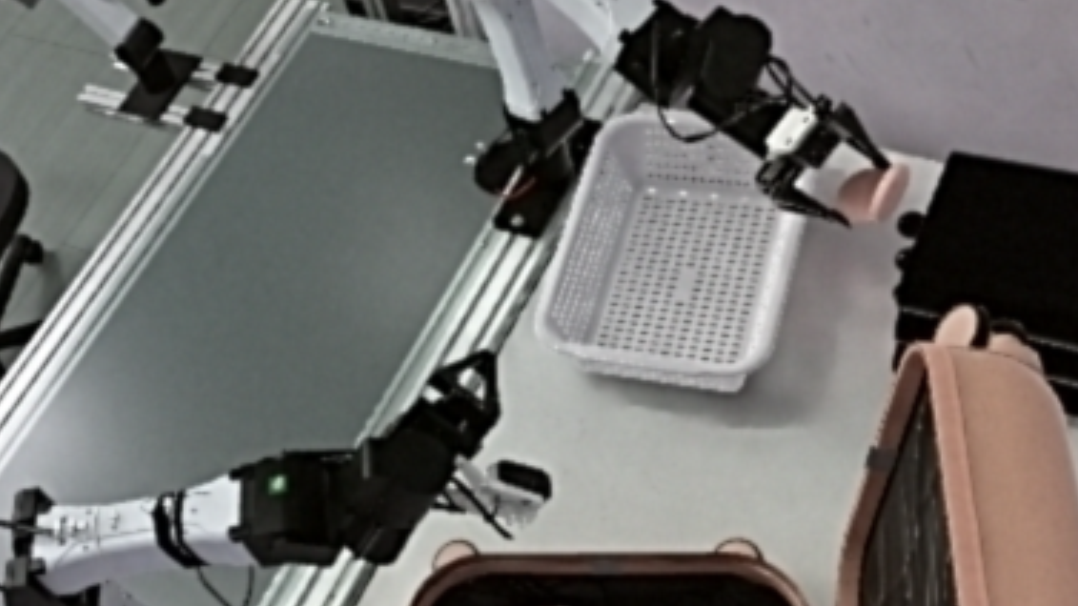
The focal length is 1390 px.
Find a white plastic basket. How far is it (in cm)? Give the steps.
Location: (619, 141)
Edges: (566, 228), (788, 288)
Size in the image = √((788 - 566)² + (288 - 228)²) = 230 px
True size ≈ 26.9 cm
Distance from the camera = focal length × true size / size in the image = 1390 × 26.9 / 230 = 162.6 cm
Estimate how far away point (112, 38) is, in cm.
202.8
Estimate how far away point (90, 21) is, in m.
2.019
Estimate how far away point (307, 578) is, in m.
1.586
